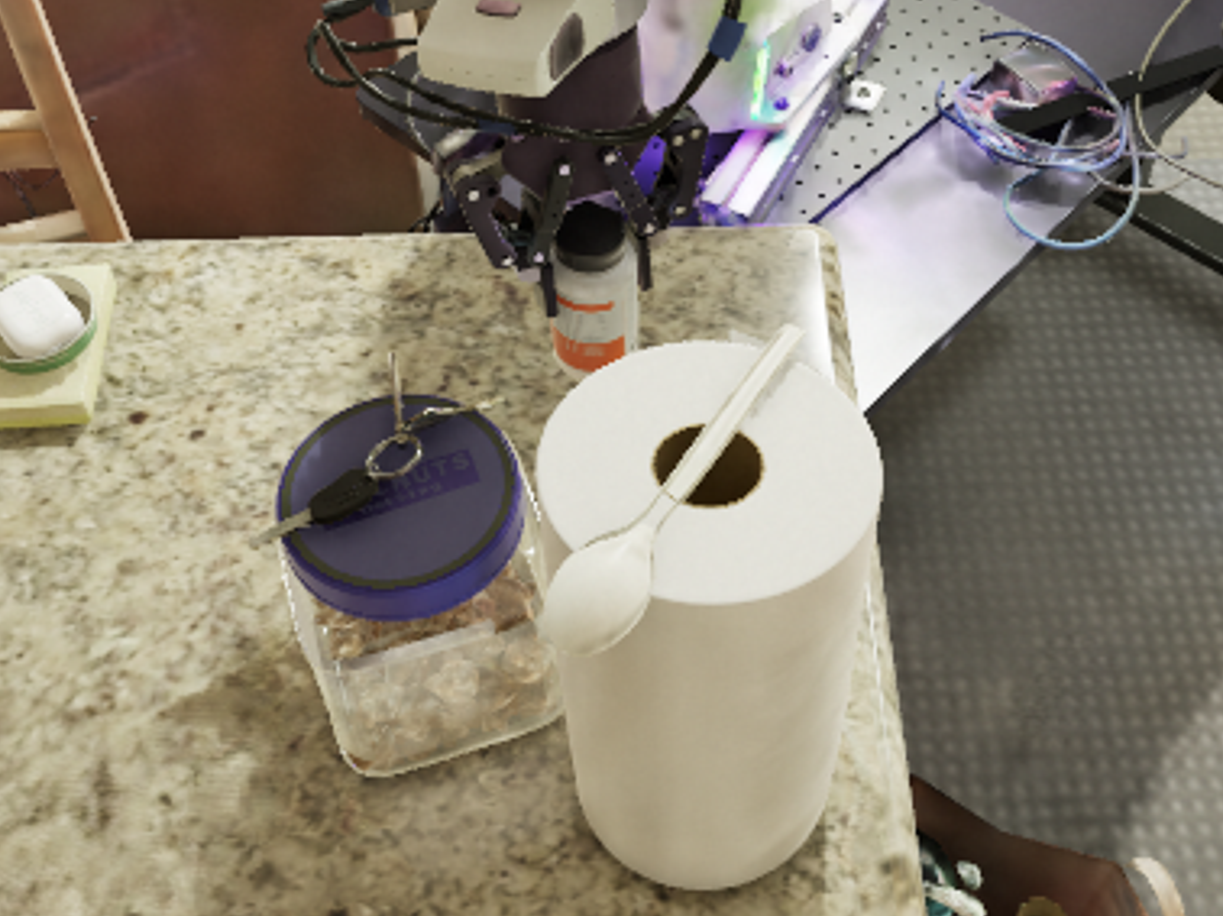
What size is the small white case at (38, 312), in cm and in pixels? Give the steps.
Real size ≈ 4.2 cm
Edge pixels: (6, 339), (62, 294)
Apparent size = √((62 − 6)² + (339 − 294)²) = 72 px
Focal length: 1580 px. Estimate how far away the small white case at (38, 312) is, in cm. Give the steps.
Distance from the camera = focal length × real size ÷ apparent size = 1580 × 4.2 ÷ 72 = 92.2 cm
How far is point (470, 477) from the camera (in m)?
0.743
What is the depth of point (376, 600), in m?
0.707
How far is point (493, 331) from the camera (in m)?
1.025
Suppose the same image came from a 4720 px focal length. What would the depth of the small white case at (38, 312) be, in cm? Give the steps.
Distance from the camera = focal length × real size ÷ apparent size = 4720 × 4.2 ÷ 72 = 275.3 cm
